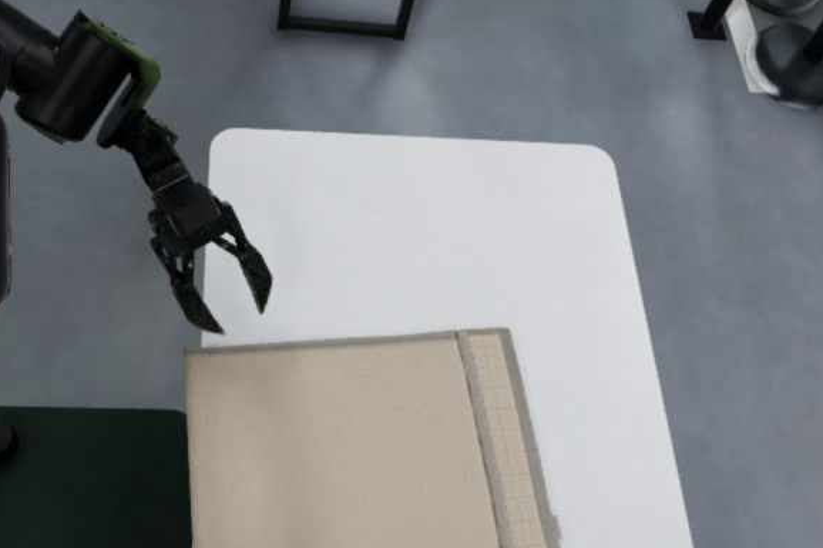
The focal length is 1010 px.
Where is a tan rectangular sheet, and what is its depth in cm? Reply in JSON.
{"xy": [359, 429], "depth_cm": 123.7}
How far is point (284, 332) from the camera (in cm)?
129.3
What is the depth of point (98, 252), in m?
2.187
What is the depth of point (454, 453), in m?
1.241
